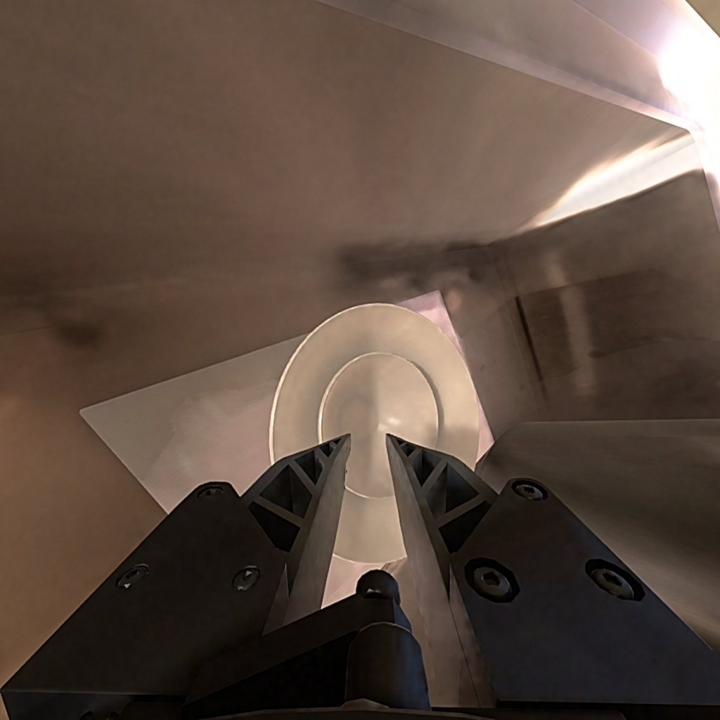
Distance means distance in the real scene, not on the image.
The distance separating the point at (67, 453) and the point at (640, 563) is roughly thirty-seven centimetres.
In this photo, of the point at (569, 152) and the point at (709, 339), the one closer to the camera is the point at (569, 152).
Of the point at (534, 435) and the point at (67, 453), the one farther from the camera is the point at (534, 435).
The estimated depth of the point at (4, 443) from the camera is fifteen centimetres.
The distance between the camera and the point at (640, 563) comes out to eighteen centimetres.
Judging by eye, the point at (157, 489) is seventeen centimetres from the camera.
